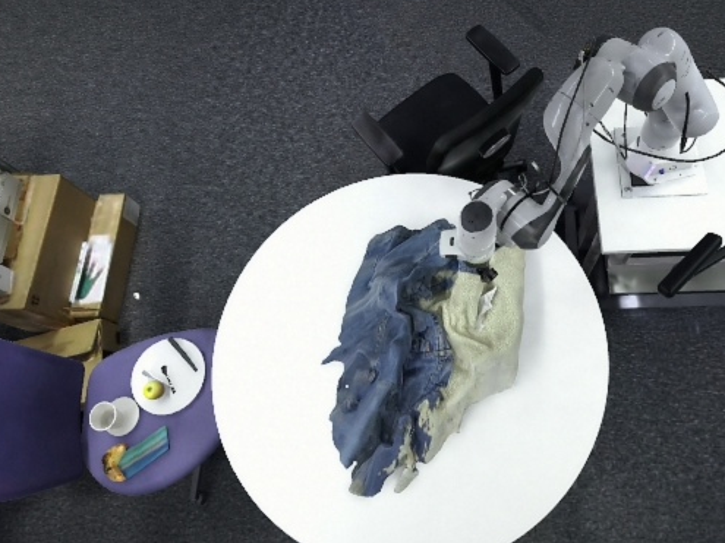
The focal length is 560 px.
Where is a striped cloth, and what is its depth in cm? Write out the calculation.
Position in the image: (129, 458)
Edge pixels: (120, 470), (168, 434)
Size in the image = √((168 − 120)² + (470 − 434)²) = 60 px
True size ≈ 18.6 cm
Depth = focal length × true size / size in the image = 560 × 18.6 / 60 = 173.6 cm
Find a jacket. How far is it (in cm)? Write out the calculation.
Position in the image: (422, 340)
Edge pixels: (339, 333), (496, 393)
Size in the image = √((496 − 339)² + (393 − 333)²) = 168 px
True size ≈ 50.1 cm
Depth = focal length × true size / size in the image = 560 × 50.1 / 168 = 167.0 cm
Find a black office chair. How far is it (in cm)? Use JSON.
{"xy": [456, 139], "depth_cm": 166.8}
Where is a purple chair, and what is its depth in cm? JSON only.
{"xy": [22, 428], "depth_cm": 169.3}
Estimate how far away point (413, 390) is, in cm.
161.2
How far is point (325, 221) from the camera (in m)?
1.881
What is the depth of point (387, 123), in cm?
230.6
